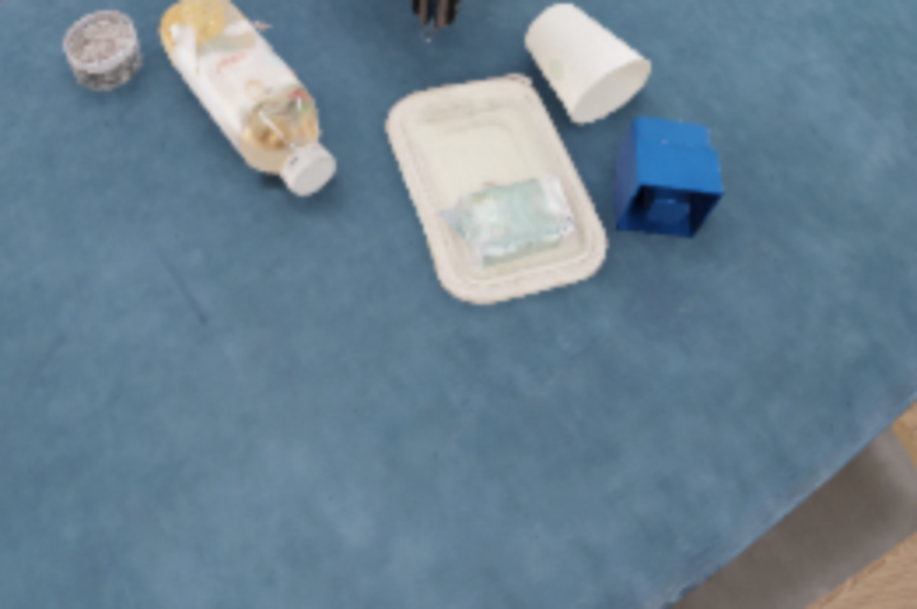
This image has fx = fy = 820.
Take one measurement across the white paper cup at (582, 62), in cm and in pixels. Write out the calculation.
Real size: about 9.7 cm
Edges: (537, 17), (622, 103)
Size in pixels = sqrt((622 - 537)^2 + (103 - 17)^2) = 121 px
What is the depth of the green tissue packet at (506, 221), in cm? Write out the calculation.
Real size: about 7.7 cm
Edges: (462, 234), (566, 206)
Size in pixels = sqrt((566 - 462)^2 + (234 - 206)^2) = 108 px
Depth = focal length * real size / size in pixels = 820 * 7.7 / 108 = 58.5 cm
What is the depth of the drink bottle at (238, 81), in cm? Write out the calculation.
Real size: about 6.2 cm
Edges: (206, 106), (276, 54)
Size in pixels = sqrt((276 - 206)^2 + (106 - 54)^2) = 87 px
Depth = focal length * real size / size in pixels = 820 * 6.2 / 87 = 58.4 cm
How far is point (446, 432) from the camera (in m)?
0.506
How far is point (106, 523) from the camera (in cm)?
46.6
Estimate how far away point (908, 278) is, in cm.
57.5
